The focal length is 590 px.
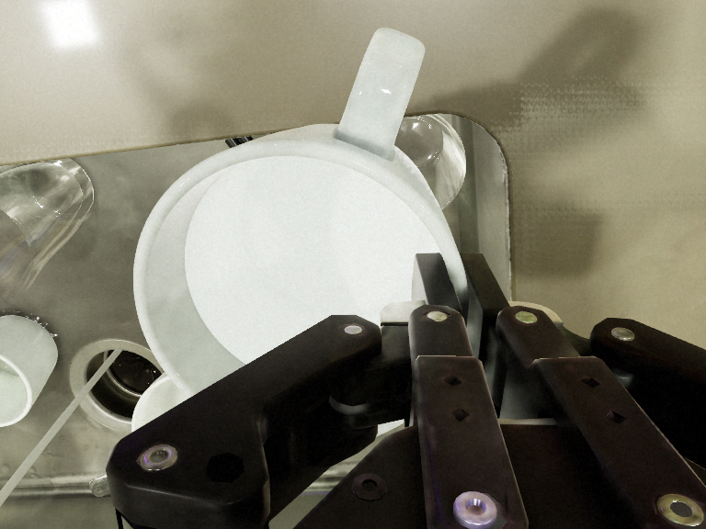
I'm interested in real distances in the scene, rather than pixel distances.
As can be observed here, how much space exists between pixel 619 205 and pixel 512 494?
23.2cm

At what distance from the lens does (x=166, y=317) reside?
0.560 feet

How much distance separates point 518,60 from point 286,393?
0.205 m

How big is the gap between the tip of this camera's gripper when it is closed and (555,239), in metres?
0.134

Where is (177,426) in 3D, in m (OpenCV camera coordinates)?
(-0.027, 0.025, 0.091)

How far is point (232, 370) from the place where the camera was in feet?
0.611

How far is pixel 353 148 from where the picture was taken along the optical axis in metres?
0.144

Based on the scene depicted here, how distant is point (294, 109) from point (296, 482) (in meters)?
0.196

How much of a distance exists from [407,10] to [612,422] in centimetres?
20.8

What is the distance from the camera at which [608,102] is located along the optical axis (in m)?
0.256

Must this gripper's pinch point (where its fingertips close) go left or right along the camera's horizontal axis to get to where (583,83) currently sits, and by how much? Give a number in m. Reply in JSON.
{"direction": "right", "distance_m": 0.072}

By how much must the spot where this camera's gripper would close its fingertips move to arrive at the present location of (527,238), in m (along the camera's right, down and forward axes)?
(0.057, -0.019, 0.113)

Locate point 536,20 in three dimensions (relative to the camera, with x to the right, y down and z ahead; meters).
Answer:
(0.077, -0.102, 0.245)

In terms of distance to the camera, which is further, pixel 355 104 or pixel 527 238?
pixel 527 238

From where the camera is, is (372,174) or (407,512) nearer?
(407,512)

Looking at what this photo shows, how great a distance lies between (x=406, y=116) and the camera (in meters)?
0.266

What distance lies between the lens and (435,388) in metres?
0.094

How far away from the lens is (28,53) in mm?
271

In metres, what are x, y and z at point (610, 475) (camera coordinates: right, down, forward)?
(0.034, 0.028, 0.078)

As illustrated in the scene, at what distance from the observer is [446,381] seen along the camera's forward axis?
0.318ft

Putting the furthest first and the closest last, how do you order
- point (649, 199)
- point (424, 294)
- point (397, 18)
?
point (649, 199)
point (397, 18)
point (424, 294)

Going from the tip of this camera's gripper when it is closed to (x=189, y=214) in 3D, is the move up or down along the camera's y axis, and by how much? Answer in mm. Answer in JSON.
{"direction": "up", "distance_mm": 20}

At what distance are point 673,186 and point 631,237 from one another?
0.029 m

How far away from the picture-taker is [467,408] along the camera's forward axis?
0.293 feet

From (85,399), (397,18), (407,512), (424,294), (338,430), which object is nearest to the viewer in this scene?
(407,512)

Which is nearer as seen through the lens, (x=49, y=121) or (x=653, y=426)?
(x=653, y=426)
